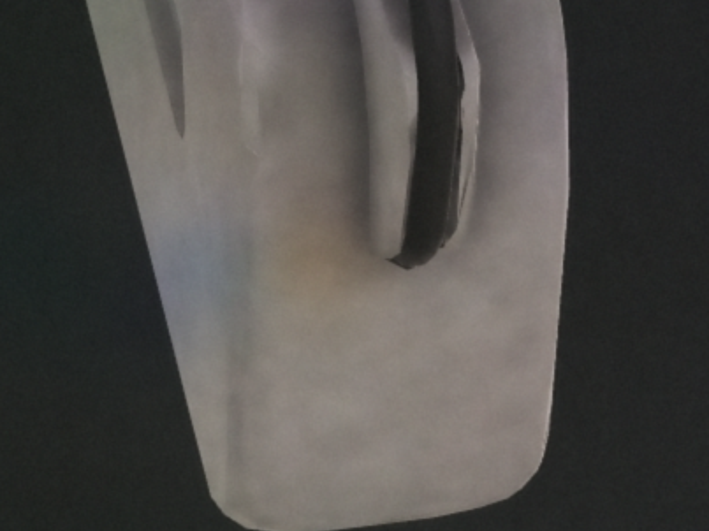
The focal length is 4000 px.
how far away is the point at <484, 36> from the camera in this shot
approximately 38.9 cm
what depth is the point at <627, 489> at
approximately 90.6 cm
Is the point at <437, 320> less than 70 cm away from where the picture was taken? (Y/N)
Y
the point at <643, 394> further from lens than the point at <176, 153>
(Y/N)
Y
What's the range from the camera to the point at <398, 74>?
approximately 37.2 cm
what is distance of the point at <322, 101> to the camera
approximately 38.7 cm
